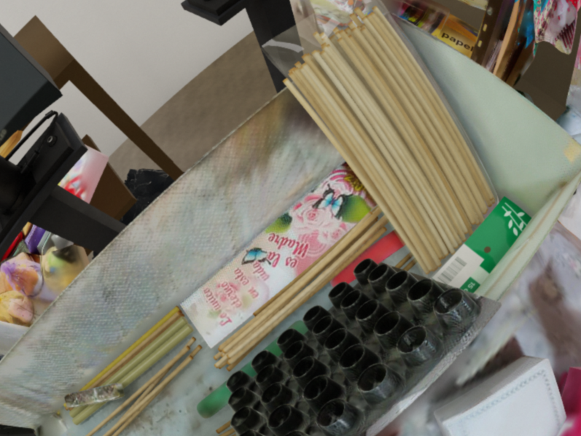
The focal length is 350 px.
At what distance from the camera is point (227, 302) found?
0.798 ft

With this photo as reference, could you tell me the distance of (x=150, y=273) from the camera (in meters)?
0.210

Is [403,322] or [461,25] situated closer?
[403,322]

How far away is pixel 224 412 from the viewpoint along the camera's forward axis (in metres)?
0.212

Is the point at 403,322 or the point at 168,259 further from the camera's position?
the point at 168,259

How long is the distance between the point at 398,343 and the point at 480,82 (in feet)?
0.489

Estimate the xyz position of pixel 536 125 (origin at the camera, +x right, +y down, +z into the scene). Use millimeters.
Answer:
(136, -49, 156)

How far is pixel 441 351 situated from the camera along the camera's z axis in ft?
0.409

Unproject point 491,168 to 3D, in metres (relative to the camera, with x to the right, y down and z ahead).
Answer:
(0.137, -0.033, 0.211)

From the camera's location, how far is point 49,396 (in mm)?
216

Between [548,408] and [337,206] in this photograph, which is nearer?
[548,408]

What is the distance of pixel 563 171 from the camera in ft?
0.513

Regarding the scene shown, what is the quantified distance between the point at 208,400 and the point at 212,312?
0.064 metres

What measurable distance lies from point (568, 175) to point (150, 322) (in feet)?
0.965

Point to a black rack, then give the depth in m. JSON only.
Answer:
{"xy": [277, 410], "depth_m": 0.150}

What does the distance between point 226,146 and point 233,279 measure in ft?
0.346

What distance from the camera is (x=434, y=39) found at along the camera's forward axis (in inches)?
7.04

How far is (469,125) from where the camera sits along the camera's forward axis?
0.204m

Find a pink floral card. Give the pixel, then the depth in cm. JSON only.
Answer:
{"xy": [235, 286], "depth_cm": 24.7}

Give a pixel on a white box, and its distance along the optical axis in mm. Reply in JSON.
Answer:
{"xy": [469, 426], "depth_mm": 123}
